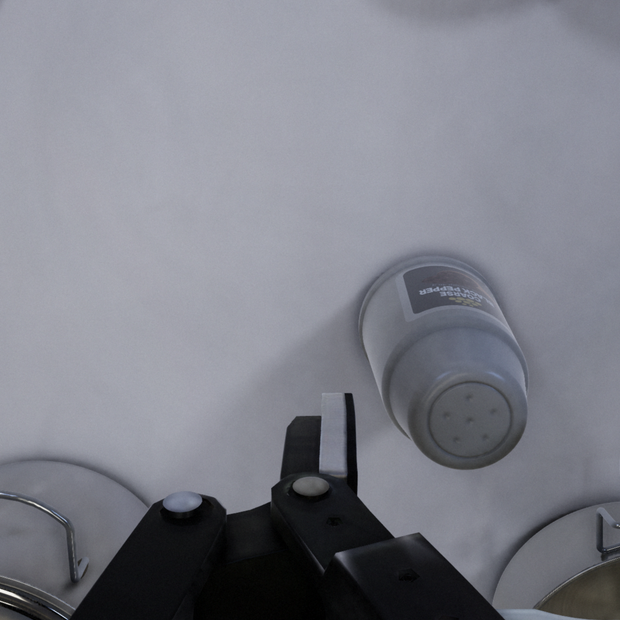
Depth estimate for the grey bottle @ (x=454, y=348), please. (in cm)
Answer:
17.7
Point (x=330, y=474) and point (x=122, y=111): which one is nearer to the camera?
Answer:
point (x=330, y=474)
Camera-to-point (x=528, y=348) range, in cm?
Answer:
24.4
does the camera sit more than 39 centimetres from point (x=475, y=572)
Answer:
no
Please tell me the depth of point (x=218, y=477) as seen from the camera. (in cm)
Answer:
25.9
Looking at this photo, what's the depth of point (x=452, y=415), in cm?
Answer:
17.3
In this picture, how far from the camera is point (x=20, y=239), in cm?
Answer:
23.7
